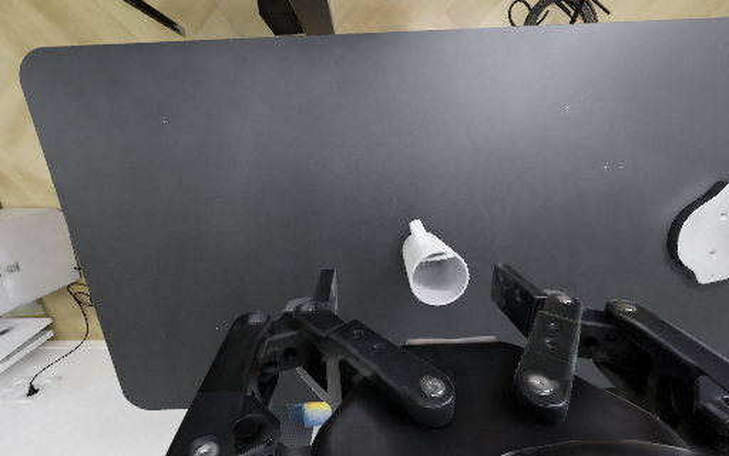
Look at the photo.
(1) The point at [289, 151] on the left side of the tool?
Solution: yes
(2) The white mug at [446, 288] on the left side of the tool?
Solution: no
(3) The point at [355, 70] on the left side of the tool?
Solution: yes
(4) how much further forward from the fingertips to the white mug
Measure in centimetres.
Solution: 24.5 cm
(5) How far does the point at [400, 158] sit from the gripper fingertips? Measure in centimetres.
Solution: 35.4 cm
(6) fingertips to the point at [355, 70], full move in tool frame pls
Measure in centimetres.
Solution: 3.1 cm left, 18.0 cm up and 35.2 cm forward
